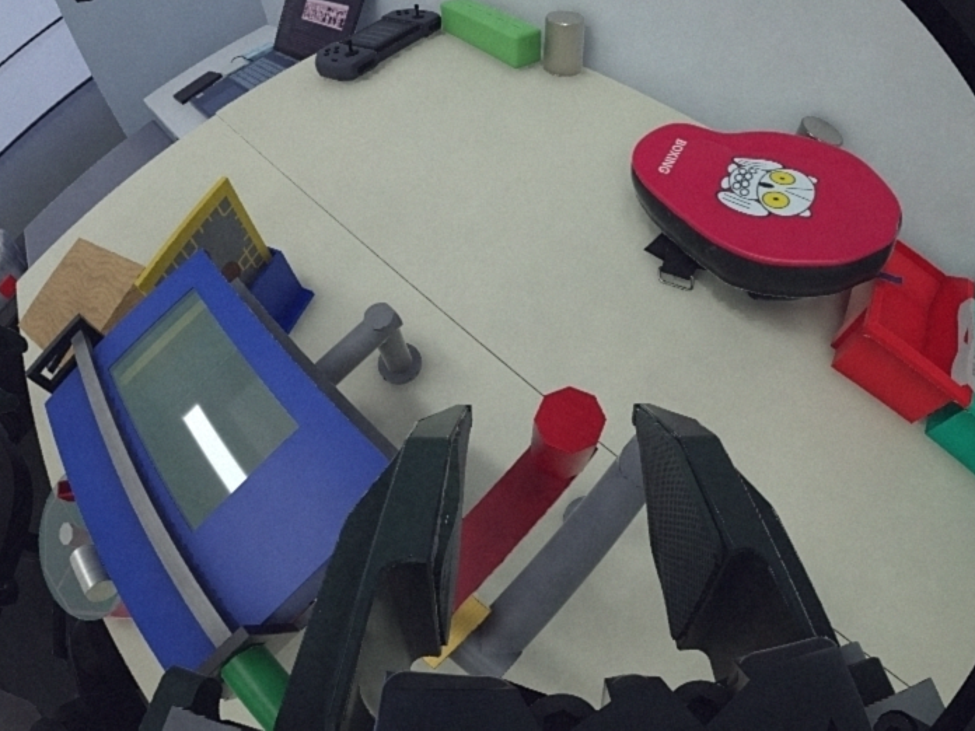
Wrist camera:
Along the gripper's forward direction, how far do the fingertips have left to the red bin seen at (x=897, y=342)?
~163 mm
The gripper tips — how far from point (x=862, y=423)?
~363 mm
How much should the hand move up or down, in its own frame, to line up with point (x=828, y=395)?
down: 132 mm
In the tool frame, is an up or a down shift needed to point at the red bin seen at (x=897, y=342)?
down
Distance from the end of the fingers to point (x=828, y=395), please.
~346 mm
